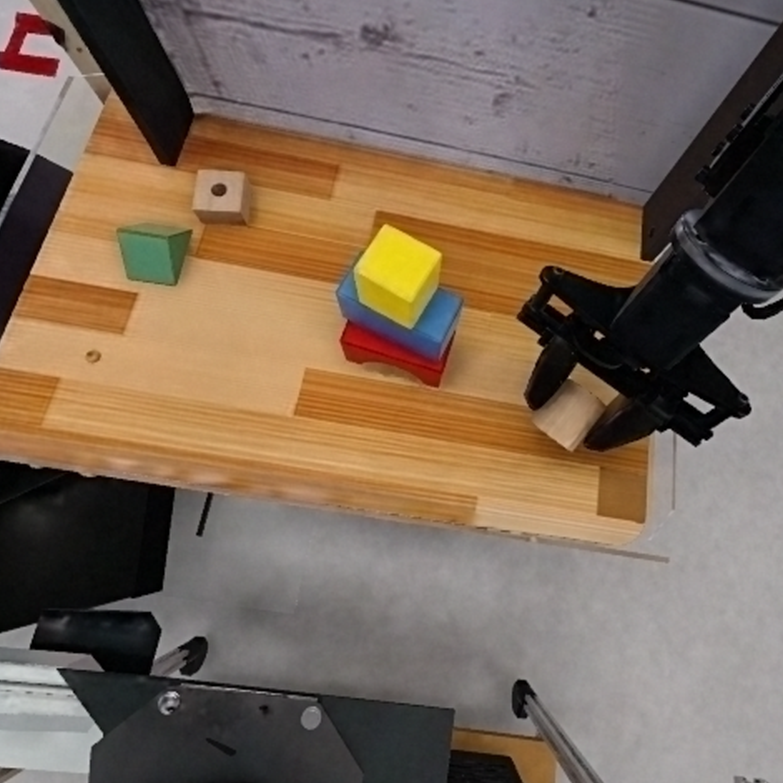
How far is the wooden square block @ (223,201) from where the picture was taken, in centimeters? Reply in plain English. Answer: Close to 27.2 centimetres.
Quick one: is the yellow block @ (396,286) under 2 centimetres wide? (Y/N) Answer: N.
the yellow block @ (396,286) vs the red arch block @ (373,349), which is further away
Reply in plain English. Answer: Farther: the red arch block
